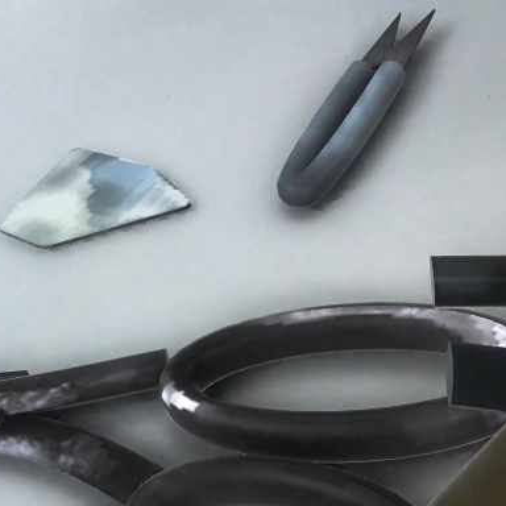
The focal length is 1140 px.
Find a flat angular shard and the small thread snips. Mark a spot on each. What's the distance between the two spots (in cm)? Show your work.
Flat angular shard: at (88, 178), depth ≈ 36.0 cm
Small thread snips: at (359, 104), depth ≈ 34.6 cm
Gap across the image ≈ 8.7 cm
Depth gap = 36.0 - 34.6 = 1.4 cm
Total distance = √(gap across the image² + depth gap²) = √(8.7² + 1.4²) = 8.8 cm
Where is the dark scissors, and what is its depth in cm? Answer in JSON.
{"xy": [365, 434], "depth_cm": 23.6}
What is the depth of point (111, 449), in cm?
25.2
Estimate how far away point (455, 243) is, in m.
0.299
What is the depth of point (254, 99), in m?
0.383
